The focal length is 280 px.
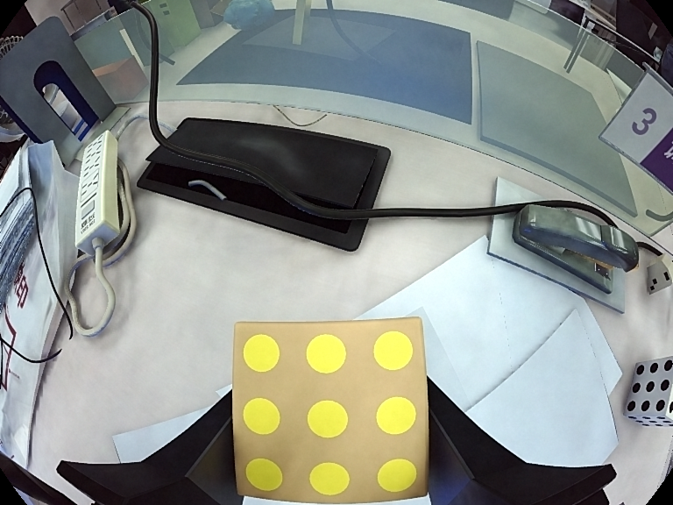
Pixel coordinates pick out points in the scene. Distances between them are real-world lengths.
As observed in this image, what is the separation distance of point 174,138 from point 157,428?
0.29 meters

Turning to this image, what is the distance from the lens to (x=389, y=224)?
21.7 centimetres

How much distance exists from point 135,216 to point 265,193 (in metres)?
0.15

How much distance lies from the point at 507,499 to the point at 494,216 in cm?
22.1

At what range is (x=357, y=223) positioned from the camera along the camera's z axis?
21.3 centimetres

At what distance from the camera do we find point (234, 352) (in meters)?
0.07

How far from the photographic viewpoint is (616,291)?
0.17 metres

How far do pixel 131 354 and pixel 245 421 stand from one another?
0.646 ft

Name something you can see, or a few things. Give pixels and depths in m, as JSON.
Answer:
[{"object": "tan cube", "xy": [326, 430], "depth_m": 0.065}, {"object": "white power strip", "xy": [95, 219], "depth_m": 0.183}, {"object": "flat rectangular plate", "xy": [514, 256], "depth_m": 0.194}, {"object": "grey stapler", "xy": [554, 239], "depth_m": 0.169}, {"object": "grey bookend", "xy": [102, 100], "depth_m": 0.304}, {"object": "black cable", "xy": [152, 103], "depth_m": 0.167}]

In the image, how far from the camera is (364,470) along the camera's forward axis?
0.196 ft

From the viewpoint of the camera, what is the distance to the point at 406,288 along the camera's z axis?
0.19 m

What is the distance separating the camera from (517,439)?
0.14m

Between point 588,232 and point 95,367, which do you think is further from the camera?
point 95,367

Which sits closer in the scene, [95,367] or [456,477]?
[456,477]

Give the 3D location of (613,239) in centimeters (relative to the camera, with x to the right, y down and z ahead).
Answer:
(22.0, -1.0, 13.9)

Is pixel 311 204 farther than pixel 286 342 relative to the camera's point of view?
Yes

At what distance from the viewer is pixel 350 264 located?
8.10 inches

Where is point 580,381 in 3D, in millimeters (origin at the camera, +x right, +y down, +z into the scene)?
(206, 109, 149)
